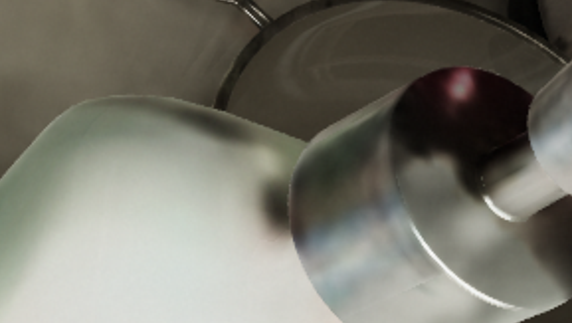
1. the depth at the point at (139, 167)?
About 23.4 cm.
2. Compute the depth of the point at (234, 84) in camera coordinates.
I'd estimate 71.3 cm.
3. What's the distance from my viewpoint to the point at (202, 14)?
The camera is 77.6 cm from the point at (202, 14).
4. Tell me the distance between the camera and the point at (448, 100).
The camera is 20.9 cm from the point at (448, 100).
5. So how far is the point at (234, 84) from the point at (141, 300)?
They're about 49.2 cm apart.
